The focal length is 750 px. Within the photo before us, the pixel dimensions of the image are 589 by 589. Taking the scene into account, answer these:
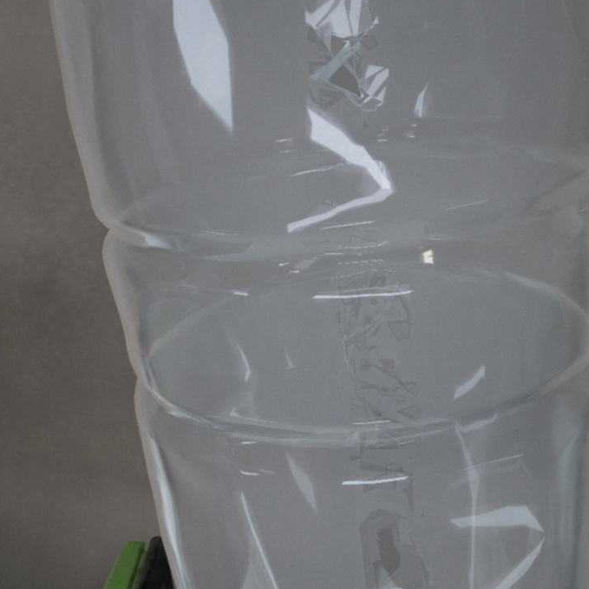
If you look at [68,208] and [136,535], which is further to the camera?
[136,535]

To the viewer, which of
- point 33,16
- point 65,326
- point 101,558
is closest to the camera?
point 33,16

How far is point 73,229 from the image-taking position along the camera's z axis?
0.538 ft

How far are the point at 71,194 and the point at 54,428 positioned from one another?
0.059 meters

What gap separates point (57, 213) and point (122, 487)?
0.070 meters

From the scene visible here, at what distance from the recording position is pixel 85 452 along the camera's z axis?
184 millimetres

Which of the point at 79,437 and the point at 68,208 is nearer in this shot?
the point at 68,208

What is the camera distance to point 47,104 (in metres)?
0.155

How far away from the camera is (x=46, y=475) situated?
18.8cm

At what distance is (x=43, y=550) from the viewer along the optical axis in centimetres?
19.6

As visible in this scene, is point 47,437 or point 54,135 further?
point 47,437

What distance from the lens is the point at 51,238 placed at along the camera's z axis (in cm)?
16.5

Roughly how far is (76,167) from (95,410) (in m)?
0.058

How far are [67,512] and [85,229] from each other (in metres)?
0.076

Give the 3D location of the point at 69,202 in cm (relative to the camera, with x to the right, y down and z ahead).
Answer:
(-4.8, -2.0, 16.2)

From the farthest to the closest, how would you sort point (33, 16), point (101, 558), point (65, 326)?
point (101, 558) → point (65, 326) → point (33, 16)

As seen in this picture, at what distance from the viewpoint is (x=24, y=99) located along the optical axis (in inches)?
6.11

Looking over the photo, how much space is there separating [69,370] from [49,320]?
0.043ft

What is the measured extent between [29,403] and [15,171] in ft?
0.185

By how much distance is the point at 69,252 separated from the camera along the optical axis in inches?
6.53

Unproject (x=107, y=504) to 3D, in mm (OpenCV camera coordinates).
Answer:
(-47, 53, 189)

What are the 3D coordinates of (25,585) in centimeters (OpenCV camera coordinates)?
(-7.2, 7.8, 20.1)

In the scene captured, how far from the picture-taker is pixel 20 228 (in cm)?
16.5
